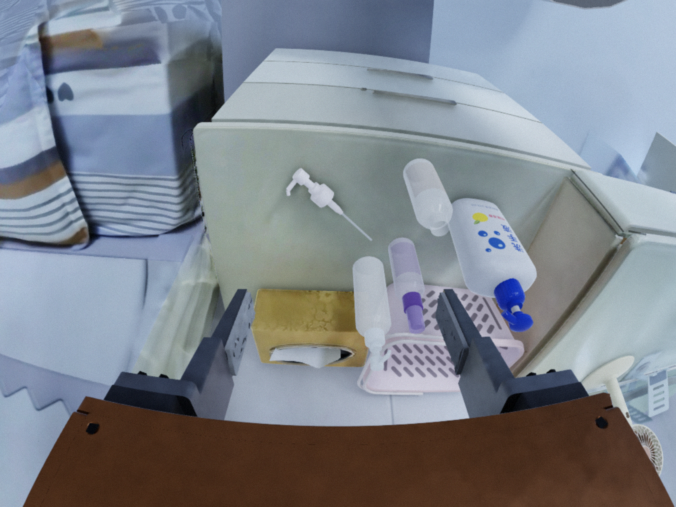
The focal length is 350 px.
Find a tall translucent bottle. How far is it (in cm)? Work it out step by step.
Position in the image: (375, 305)
Edge pixels: (354, 297), (387, 294)
Apparent size = √((387 - 354)² + (297 - 294)²) = 33 px
Actual size ≈ 4.4 cm
Depth = focal length × actual size / apparent size = 350 × 4.4 / 33 = 46.7 cm
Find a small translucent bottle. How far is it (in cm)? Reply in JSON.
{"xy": [432, 212], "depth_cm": 32.6}
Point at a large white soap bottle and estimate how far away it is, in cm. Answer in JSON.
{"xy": [483, 231], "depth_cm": 37.2}
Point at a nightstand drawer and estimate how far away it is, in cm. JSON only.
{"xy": [289, 72], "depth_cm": 57.4}
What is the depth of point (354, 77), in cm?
57.7
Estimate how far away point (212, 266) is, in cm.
54.0
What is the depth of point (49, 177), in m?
0.453
